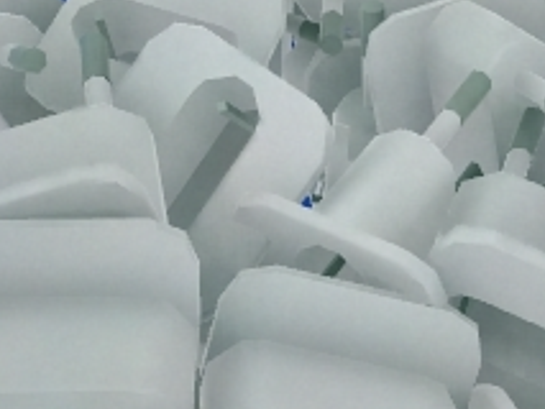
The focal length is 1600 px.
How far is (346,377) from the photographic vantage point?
197 millimetres

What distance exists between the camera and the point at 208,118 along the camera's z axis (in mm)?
227

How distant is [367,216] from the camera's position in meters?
0.206

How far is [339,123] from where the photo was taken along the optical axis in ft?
0.839

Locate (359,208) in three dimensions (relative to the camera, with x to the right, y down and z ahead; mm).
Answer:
(11, 0, 207)

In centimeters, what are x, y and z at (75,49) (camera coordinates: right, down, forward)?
(-3.0, -2.4, 24.7)

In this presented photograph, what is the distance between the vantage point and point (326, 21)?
0.259 metres

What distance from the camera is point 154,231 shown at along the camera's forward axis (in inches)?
7.50

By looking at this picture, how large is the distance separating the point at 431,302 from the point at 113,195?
4.2cm

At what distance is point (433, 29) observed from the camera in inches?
9.72

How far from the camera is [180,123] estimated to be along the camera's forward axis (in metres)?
0.222

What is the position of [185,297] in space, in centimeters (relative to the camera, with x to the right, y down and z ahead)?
(-1.0, 1.1, 19.4)

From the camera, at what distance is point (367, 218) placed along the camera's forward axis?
206 millimetres
